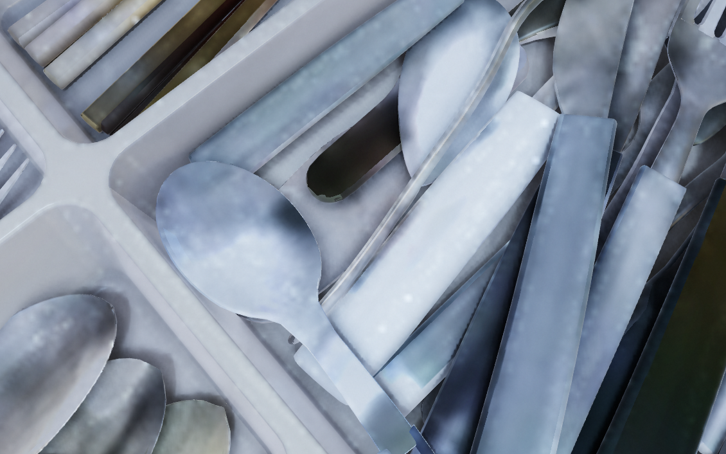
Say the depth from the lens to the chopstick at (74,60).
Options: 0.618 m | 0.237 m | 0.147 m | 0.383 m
0.237 m
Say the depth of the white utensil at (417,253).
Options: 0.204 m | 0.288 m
0.204 m
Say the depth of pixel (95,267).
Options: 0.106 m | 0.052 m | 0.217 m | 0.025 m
0.217 m
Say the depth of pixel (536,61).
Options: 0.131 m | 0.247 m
0.247 m
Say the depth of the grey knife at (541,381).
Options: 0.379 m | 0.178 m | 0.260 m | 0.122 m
0.178 m
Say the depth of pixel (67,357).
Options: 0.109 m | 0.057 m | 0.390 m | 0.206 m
0.206 m
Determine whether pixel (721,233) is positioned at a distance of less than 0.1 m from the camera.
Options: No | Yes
No
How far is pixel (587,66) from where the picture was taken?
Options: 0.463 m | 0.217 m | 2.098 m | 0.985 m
0.217 m
